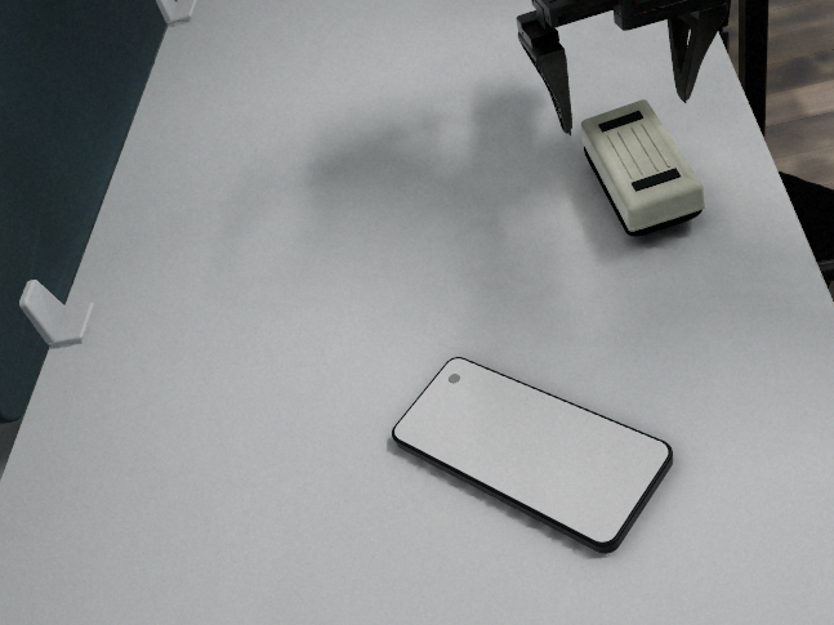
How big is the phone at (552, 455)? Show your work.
True span ≈ 15.9 cm
Endpoints: (425, 388), (646, 505)
Apparent span = √((646 − 425)² + (505 − 388)²) = 250 px
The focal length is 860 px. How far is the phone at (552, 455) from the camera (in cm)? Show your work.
Distance from the camera = focal length × true span ÷ apparent span = 860 × 15.9 ÷ 250 = 54.7 cm
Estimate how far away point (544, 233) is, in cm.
64.5
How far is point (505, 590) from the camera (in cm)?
47.8
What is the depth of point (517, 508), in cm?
50.3
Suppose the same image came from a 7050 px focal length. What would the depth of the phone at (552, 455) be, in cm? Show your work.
Distance from the camera = focal length × true span ÷ apparent span = 7050 × 15.9 ÷ 250 = 448.4 cm
